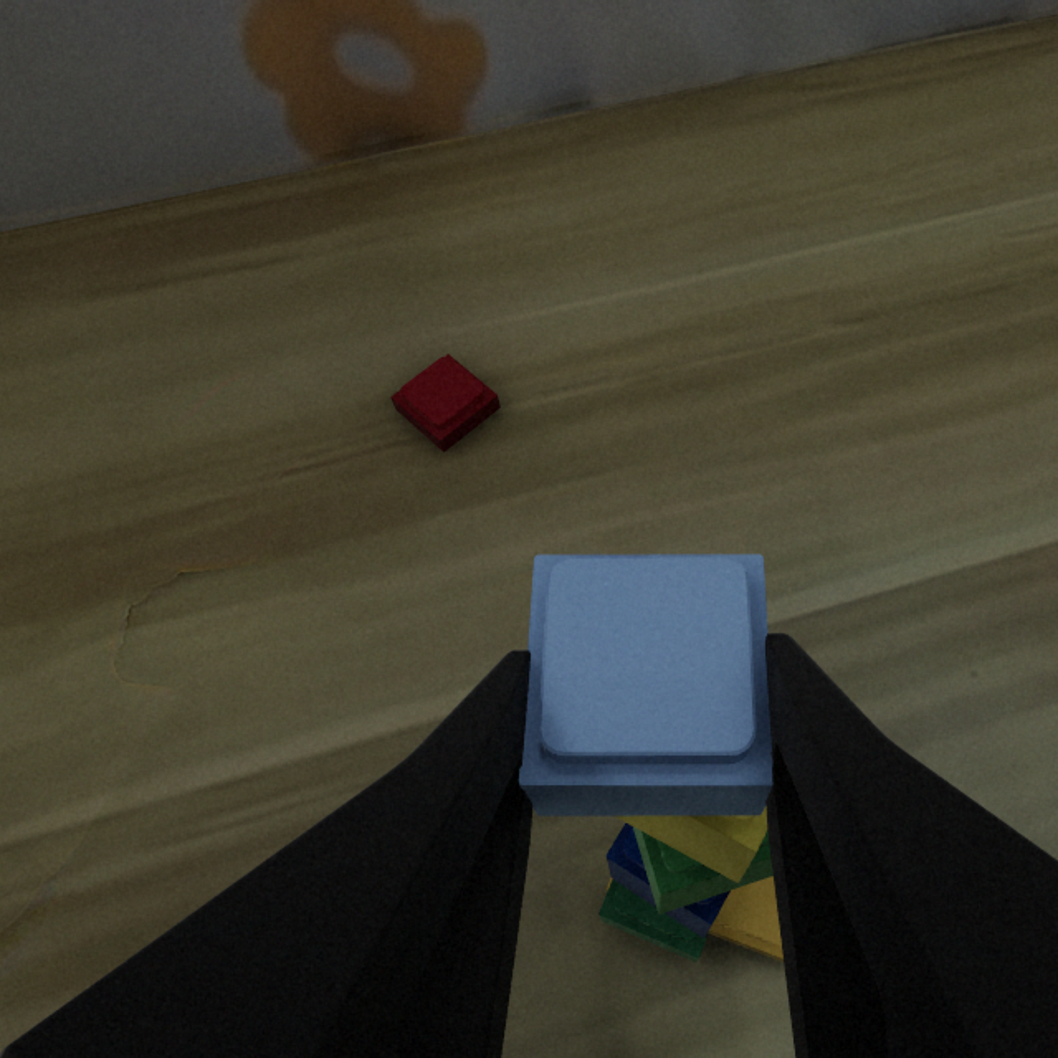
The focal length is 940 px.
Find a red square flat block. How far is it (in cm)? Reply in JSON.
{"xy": [437, 405], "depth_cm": 38.5}
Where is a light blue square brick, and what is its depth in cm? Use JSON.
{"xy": [673, 665], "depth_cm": 11.8}
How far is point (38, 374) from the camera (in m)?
0.408
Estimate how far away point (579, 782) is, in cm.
11.5
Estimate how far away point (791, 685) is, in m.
0.104
